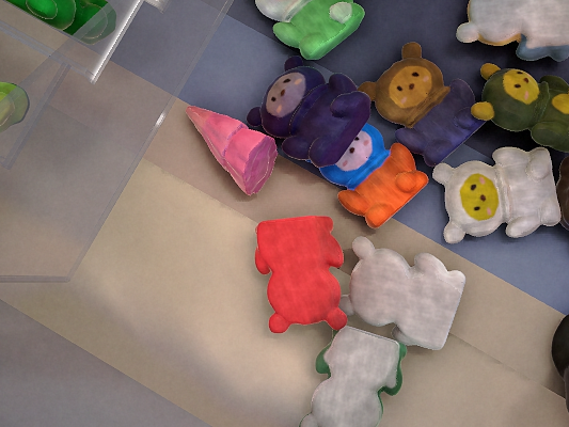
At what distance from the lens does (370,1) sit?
0.373 meters

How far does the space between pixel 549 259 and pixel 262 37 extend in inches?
6.87

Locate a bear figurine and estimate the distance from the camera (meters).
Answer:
(399, 95), 0.351 meters

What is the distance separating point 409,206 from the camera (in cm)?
36.3

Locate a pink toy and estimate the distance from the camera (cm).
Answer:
(231, 141), 34.4 cm

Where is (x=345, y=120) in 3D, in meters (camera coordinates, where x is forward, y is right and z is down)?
(0.338, 0.027, -0.041)

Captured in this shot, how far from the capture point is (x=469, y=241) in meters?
0.359

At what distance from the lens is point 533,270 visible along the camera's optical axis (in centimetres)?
35.6

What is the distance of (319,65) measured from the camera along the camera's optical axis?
372mm

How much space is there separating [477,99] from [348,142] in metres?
0.070

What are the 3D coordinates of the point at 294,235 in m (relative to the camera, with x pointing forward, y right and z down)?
(0.346, 0.004, 0.010)

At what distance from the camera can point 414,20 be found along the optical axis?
371 mm

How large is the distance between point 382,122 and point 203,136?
0.086 m

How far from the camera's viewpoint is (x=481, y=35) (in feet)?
1.147

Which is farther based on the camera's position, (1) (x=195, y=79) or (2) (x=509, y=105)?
(1) (x=195, y=79)

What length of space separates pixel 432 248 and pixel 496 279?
3.3cm

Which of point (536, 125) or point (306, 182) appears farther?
point (306, 182)

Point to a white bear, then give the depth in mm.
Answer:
(524,202), 344 mm

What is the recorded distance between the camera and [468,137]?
350 millimetres
